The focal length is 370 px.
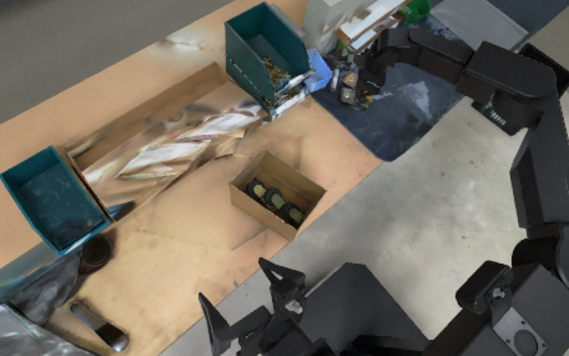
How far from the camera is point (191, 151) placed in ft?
3.066

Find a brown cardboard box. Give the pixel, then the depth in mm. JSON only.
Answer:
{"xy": [283, 175], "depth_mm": 986}

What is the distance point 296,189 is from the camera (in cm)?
101.5

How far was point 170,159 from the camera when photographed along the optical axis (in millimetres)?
922

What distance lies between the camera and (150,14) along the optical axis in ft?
8.025

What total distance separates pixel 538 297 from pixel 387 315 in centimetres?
113.2

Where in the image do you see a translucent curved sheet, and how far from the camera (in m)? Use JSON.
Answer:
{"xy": [466, 6], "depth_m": 1.339}

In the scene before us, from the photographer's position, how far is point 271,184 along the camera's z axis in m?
1.026

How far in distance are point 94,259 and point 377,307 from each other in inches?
49.10

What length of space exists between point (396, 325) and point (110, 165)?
4.508 ft

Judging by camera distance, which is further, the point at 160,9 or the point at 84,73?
the point at 160,9

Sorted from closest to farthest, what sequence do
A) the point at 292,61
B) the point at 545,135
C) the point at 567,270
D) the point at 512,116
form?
1. the point at 567,270
2. the point at 545,135
3. the point at 512,116
4. the point at 292,61

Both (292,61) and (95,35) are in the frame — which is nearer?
(292,61)

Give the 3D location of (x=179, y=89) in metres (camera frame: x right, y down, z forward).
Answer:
(-0.300, -0.251, 1.056)

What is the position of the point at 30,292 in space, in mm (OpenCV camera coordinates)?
(-576, 260, 835)

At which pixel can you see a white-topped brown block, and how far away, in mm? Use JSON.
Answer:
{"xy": [366, 15], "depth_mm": 1130}

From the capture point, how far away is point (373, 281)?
1.726 m

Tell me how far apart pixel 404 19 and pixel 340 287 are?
3.688 feet

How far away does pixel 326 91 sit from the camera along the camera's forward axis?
1166 millimetres

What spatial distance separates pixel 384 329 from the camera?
1.654m
